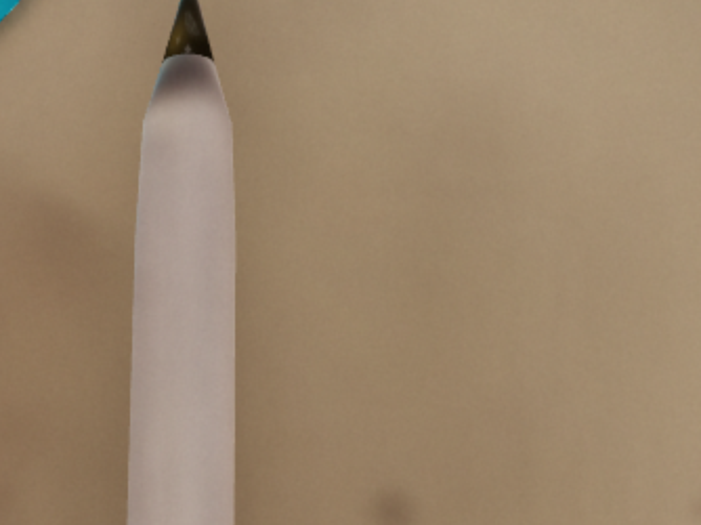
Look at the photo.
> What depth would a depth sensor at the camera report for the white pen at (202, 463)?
Around 4.0 inches.
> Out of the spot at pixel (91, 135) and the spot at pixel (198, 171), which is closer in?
The spot at pixel (198, 171).
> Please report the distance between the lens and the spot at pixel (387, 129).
Around 6.9 inches.
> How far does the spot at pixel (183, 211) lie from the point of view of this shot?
Around 4.2 inches.
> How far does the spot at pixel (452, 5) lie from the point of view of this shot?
Around 7.1 inches.
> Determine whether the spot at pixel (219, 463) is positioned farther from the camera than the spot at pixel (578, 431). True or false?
False.
